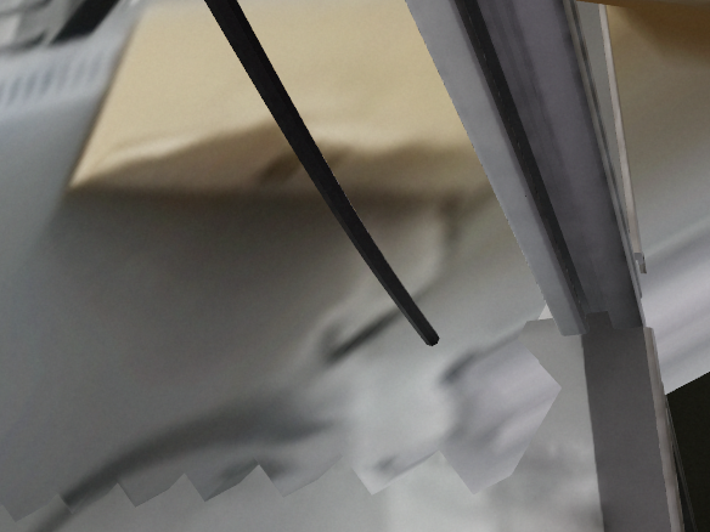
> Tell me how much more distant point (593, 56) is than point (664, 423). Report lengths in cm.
About 7.0 cm
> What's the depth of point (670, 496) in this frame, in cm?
About 30.1 cm
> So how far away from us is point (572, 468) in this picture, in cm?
About 31.3 cm
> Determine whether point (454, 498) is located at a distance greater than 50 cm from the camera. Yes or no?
No
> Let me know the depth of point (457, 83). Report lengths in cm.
About 20.1 cm
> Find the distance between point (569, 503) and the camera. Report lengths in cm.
About 30.9 cm
